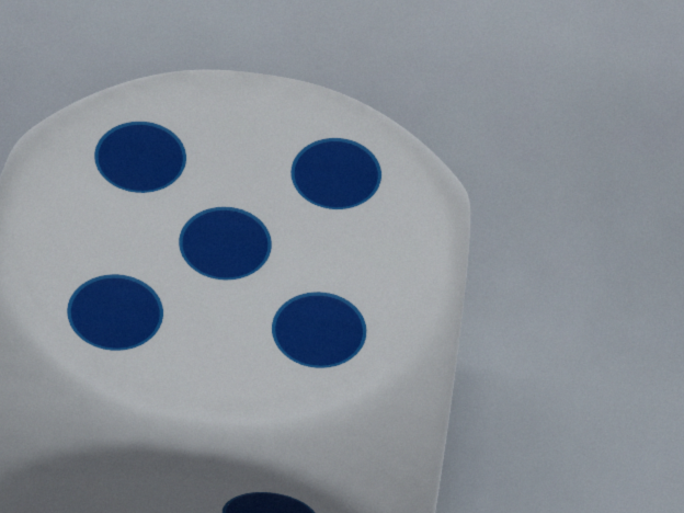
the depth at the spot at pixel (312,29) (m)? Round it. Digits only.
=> 0.62
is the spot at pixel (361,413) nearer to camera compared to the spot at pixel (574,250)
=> Yes
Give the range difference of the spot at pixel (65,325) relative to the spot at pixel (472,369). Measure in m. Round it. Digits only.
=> -0.10
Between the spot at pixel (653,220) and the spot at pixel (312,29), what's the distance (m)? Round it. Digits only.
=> 0.09
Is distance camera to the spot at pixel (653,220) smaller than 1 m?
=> Yes
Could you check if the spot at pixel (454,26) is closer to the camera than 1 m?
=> Yes
